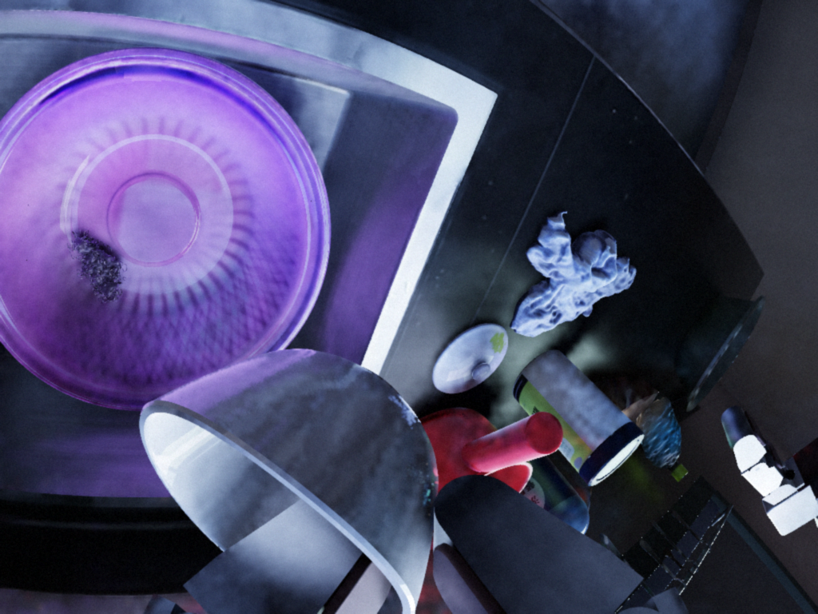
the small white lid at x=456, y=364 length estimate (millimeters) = 89
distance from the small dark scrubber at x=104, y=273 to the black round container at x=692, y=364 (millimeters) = 1083
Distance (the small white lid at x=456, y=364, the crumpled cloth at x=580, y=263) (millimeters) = 153
